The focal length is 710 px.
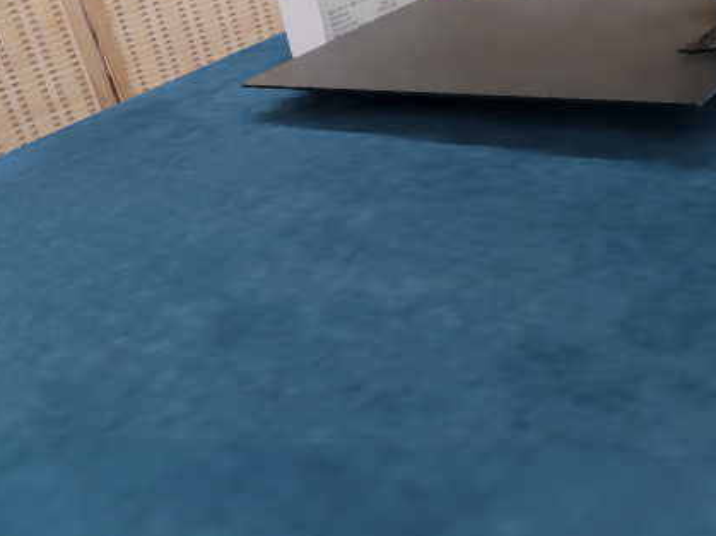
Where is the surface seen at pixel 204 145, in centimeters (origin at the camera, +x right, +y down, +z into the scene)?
(-11.3, -9.0, 49.8)

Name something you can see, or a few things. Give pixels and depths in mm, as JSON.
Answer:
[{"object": "black clipboard", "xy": [665, 23], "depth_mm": 427}]

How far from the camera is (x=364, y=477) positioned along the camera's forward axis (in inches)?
8.27

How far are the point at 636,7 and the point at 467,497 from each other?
1.249 feet

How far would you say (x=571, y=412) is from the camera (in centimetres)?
21.9

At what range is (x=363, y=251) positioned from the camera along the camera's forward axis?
32.1 centimetres

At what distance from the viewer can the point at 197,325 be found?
0.965 feet

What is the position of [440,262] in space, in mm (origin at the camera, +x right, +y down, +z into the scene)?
(31, -4, 302)

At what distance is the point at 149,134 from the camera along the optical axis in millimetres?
554

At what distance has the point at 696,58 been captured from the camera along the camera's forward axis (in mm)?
366

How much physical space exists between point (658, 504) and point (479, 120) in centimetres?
28.3

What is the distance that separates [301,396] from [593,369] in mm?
92

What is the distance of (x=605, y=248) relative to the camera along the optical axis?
288 millimetres

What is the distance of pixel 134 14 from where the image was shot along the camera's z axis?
1146 millimetres
